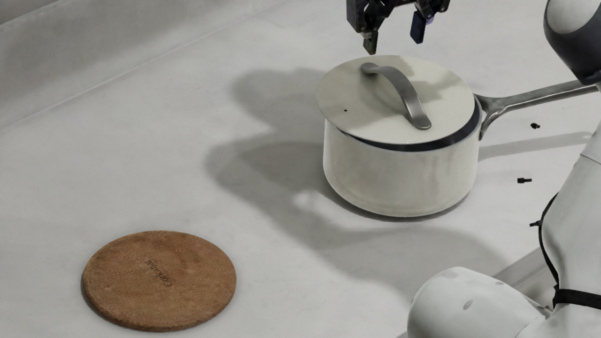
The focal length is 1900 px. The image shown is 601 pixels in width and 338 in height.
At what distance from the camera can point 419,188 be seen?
7.764 ft

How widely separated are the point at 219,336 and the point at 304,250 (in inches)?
7.62

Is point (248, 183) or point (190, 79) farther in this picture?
point (190, 79)

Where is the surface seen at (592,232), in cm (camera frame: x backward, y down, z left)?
(-170.9, 5.7, -26.3)

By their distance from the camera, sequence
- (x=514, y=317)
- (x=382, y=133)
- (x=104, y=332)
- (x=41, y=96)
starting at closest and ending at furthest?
(x=514, y=317) < (x=104, y=332) < (x=382, y=133) < (x=41, y=96)

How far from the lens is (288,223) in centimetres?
239.3

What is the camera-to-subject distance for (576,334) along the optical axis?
1694 mm

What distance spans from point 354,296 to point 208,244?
196 millimetres

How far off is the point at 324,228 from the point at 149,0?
46.1 cm

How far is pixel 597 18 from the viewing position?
5.690 ft

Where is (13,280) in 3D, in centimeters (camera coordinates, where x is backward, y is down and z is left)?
(-228.0, 13.5, 34.5)

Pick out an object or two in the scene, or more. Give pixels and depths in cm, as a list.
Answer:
- brown pot mat (181, 269): 229.4 cm

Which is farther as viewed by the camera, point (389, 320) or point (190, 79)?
point (190, 79)

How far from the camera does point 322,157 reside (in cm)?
251.2

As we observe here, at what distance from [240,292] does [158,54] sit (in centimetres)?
53.6

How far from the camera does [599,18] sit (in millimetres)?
1734

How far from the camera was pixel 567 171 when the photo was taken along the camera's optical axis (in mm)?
2508

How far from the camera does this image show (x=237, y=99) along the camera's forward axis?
2.618 meters
